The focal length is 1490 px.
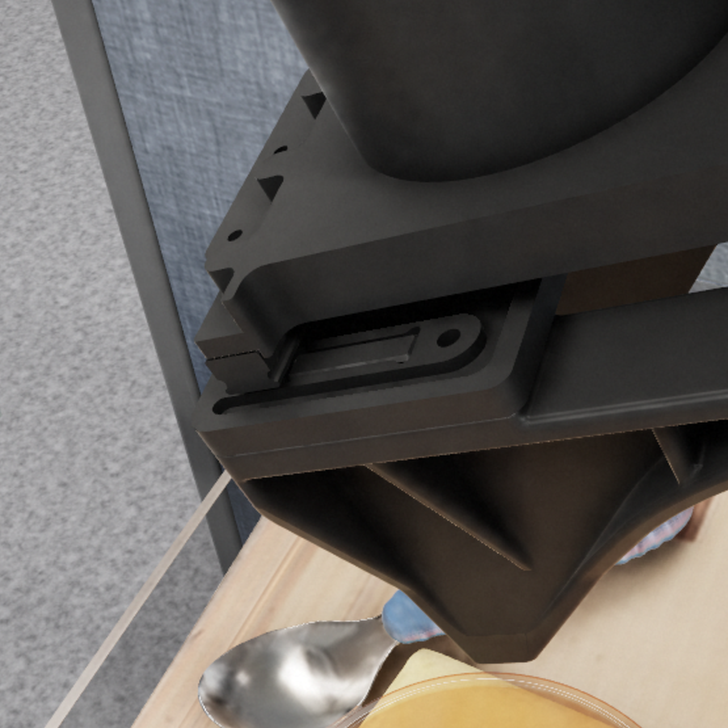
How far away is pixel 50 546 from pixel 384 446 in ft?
3.425

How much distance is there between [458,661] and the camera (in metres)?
0.361

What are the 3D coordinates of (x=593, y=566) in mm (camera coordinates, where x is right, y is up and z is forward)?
(35, -30, 224)

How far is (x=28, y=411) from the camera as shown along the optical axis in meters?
1.310

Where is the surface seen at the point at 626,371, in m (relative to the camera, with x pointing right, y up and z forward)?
(0.032, -0.001, 0.181)

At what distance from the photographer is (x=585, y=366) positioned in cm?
18.6

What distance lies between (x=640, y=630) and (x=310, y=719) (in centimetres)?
8.5

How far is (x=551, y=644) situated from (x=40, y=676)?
2.655 feet

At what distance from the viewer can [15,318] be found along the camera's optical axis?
1399mm

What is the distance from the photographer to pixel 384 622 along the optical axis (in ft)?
1.207

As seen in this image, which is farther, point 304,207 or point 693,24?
point 304,207

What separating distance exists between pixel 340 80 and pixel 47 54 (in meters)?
1.599

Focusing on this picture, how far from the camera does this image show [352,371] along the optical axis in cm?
19.7

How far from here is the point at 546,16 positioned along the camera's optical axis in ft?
0.555

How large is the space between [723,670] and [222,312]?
8.17 inches

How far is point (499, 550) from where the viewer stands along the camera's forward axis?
228 millimetres

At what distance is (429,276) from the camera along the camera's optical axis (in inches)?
7.31

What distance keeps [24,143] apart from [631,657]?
4.386ft

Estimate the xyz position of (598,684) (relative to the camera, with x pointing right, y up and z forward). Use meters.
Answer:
(0.057, -0.078, 0.360)
